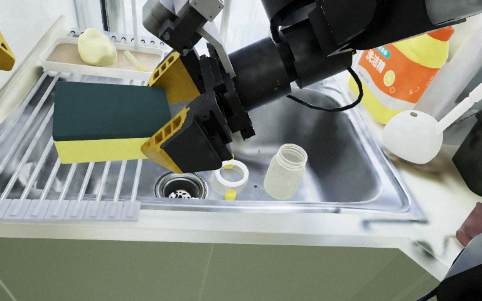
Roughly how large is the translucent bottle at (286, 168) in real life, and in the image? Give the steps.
True size ~ 12.6 cm
Edges: (273, 197), (298, 145)
Size in the image = sqrt((298 - 273)**2 + (197 - 145)**2) = 58 px
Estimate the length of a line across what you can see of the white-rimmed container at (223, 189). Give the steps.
True size ~ 8.6 cm
Edges: (217, 192), (243, 163)
Size in the image = sqrt((243 - 217)**2 + (192 - 163)**2) = 39 px
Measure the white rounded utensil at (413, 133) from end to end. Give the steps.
True size ~ 8.5 cm
Edges: (402, 158), (424, 113)
Size in the image = sqrt((424 - 402)**2 + (158 - 113)**2) = 50 px
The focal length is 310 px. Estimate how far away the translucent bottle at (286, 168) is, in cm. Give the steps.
Depth = focal length * true size / size in the image = 310 * 12.6 / 58 = 67.3 cm
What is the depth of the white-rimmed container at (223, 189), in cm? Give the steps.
Depth = focal length * true size / size in the image = 310 * 8.6 / 39 = 68.4 cm
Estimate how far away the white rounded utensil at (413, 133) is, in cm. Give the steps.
Depth = focal length * true size / size in the image = 310 * 8.5 / 50 = 52.7 cm
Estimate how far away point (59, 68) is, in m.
0.53
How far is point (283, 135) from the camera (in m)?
0.75
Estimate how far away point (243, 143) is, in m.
0.76
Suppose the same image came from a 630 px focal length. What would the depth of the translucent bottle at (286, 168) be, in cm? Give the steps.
Depth = focal length * true size / size in the image = 630 * 12.6 / 58 = 136.9 cm
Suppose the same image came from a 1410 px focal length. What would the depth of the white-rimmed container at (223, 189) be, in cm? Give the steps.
Depth = focal length * true size / size in the image = 1410 * 8.6 / 39 = 310.9 cm
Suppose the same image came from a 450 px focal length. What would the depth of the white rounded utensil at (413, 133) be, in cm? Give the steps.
Depth = focal length * true size / size in the image = 450 * 8.5 / 50 = 76.5 cm
